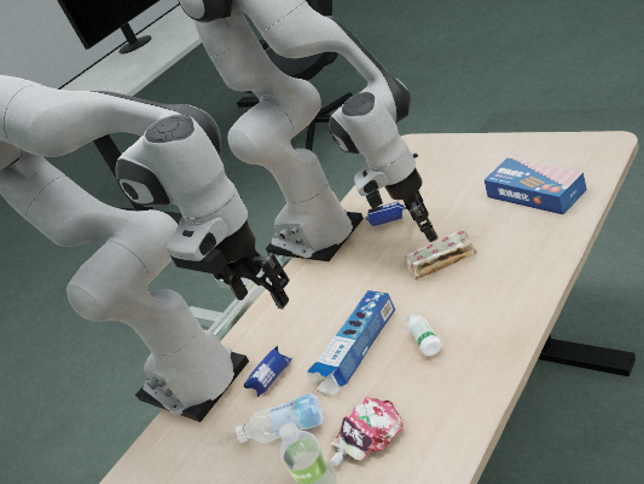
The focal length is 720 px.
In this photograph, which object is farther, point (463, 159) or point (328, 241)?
point (463, 159)

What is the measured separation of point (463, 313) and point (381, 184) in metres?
0.31

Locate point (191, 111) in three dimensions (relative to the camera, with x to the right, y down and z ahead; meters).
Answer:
(-0.200, -0.199, 1.106)

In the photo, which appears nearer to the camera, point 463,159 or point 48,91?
point 48,91

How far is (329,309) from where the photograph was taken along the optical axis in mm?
1607

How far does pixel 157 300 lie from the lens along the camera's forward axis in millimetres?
1374

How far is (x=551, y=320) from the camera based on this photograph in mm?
1349

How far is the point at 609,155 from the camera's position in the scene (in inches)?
66.08

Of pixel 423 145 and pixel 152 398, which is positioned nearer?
pixel 152 398

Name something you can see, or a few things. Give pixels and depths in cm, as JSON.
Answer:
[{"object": "foil package", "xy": [430, 259], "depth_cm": 155.5}, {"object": "blue cookie package", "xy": [337, 374], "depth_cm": 138.3}, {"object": "blue snack packet", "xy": [264, 375], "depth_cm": 145.3}, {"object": "clear bottle", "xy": [303, 466], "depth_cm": 115.0}]

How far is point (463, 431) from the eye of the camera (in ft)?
3.99

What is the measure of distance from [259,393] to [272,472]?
0.20 metres

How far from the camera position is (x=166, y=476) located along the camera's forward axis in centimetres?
138.5

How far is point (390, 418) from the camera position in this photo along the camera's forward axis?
1264 millimetres

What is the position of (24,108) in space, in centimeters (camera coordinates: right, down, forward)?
(-46.4, -20.8, 112.6)

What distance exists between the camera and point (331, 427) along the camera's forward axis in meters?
1.33

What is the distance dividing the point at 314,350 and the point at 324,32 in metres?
0.65

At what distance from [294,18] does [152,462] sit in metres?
0.91
